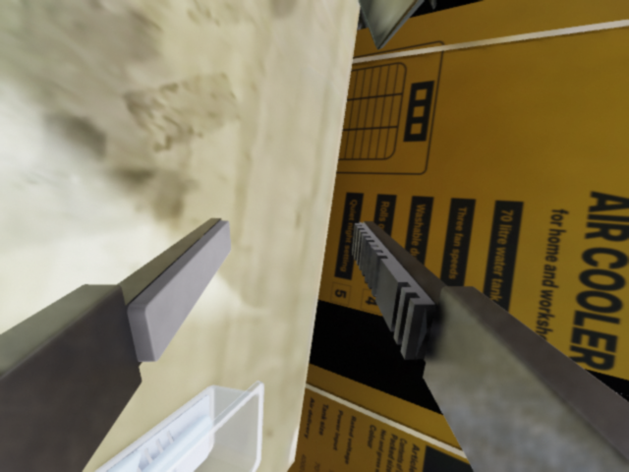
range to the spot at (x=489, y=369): 3 cm
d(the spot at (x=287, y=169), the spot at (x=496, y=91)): 46 cm
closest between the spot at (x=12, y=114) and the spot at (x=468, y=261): the spot at (x=12, y=114)
